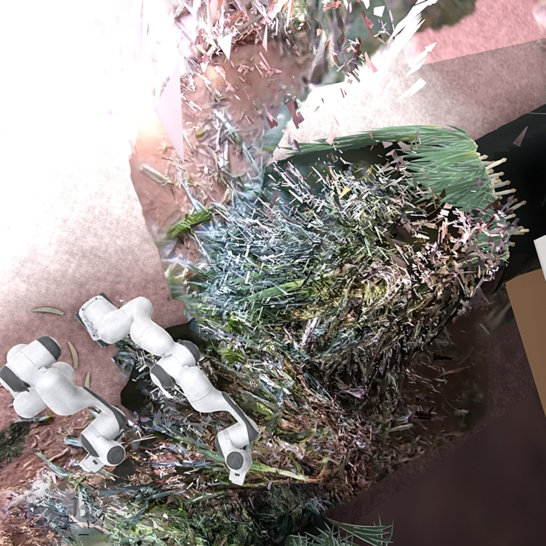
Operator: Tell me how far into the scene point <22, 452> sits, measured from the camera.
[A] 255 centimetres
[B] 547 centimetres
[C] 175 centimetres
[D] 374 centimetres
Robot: [A]
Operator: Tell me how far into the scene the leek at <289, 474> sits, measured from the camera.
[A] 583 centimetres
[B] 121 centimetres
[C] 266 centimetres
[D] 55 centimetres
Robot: [C]
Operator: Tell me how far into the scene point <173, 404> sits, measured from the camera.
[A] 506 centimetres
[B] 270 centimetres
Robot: [B]
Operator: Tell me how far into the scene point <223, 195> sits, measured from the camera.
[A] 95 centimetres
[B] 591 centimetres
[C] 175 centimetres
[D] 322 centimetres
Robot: [D]
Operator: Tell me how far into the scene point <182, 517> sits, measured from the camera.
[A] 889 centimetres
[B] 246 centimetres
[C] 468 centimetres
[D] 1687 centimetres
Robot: [B]
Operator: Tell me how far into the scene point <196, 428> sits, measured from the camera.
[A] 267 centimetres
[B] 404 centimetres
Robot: [A]
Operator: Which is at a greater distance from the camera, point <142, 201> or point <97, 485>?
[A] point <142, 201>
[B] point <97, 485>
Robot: [A]
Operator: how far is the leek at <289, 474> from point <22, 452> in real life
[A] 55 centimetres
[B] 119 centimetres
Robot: [B]
